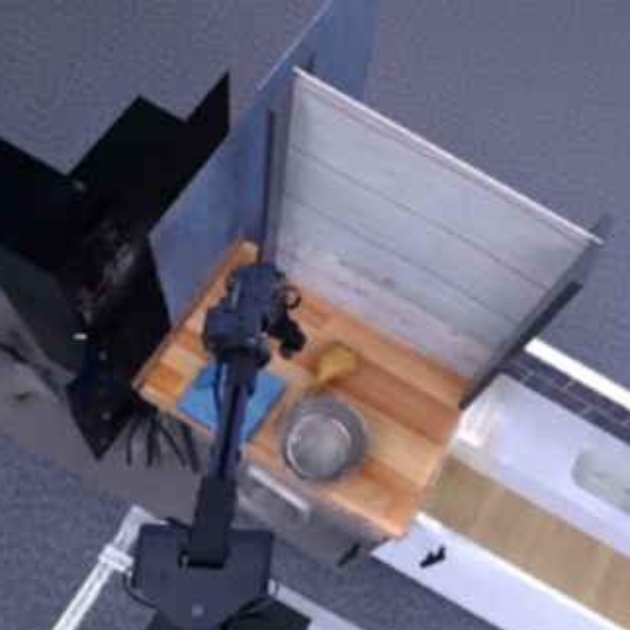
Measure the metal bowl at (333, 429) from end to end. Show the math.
Real size ≈ 11.9 cm
Edge pixels: (276, 440), (367, 440)
Size in the image = 367 - 276 = 91 px
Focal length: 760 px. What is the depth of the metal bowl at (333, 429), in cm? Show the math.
Depth = focal length · real size / size in the image = 760 · 11.9 / 91 = 99.4 cm
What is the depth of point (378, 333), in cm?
110.1
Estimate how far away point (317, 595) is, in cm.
152.9
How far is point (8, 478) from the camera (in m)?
1.497
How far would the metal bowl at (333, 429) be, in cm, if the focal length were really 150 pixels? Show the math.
Depth = focal length · real size / size in the image = 150 · 11.9 / 91 = 19.6 cm
